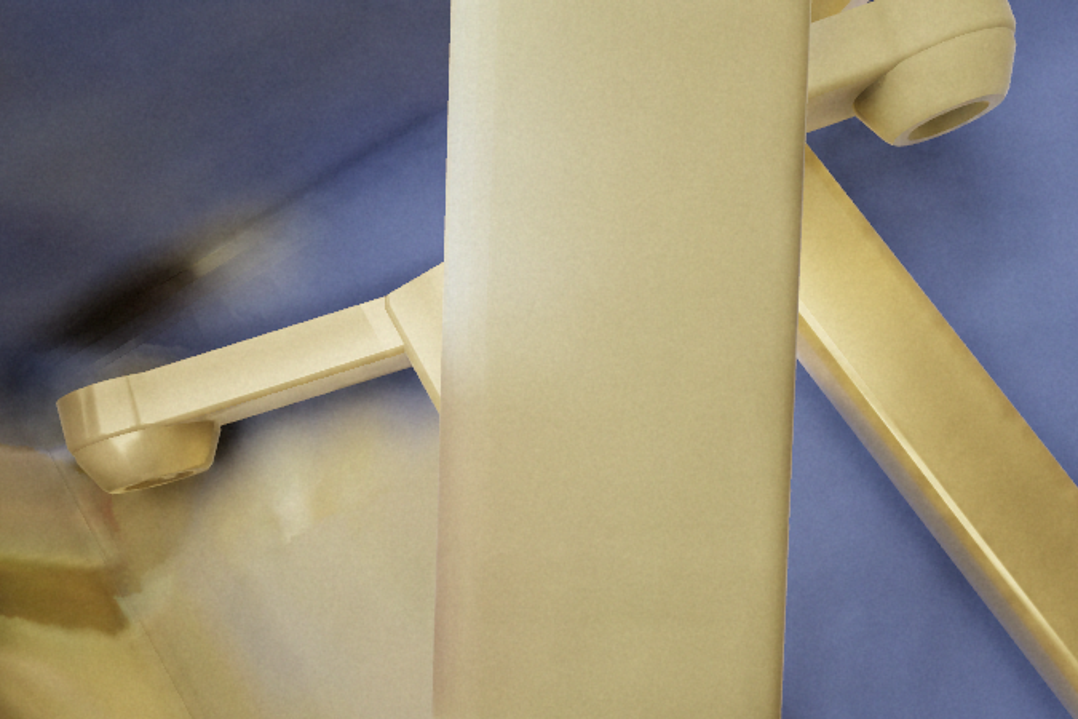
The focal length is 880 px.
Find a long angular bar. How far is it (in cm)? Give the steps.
Position in the image: (928, 424)
Opposite edges: (921, 519), (1034, 431)
Size in the image = sqrt((1034 - 921)^2 + (519 - 431)^2) = 143 px
Real size ≈ 3.8 cm
Depth = focal length * real size / size in the image = 880 * 3.8 / 143 = 23.4 cm
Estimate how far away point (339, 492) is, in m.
0.28
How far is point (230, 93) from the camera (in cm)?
21.0
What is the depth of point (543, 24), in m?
0.07
